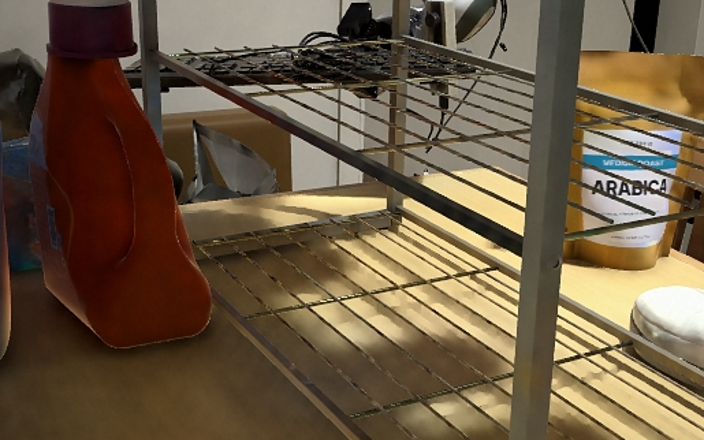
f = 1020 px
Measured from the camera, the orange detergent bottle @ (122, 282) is eighty-six centimetres away.
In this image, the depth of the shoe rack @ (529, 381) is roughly fifty-one centimetres.
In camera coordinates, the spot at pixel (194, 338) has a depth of ninety-one centimetres.
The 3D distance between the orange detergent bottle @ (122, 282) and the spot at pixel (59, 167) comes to eleven centimetres.
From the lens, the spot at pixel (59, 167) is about eighty-eight centimetres away.
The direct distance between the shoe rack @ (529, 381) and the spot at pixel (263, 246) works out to sixty-four centimetres.
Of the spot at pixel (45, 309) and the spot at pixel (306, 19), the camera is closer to the spot at pixel (45, 309).
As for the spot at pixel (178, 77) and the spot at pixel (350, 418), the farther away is the spot at pixel (178, 77).
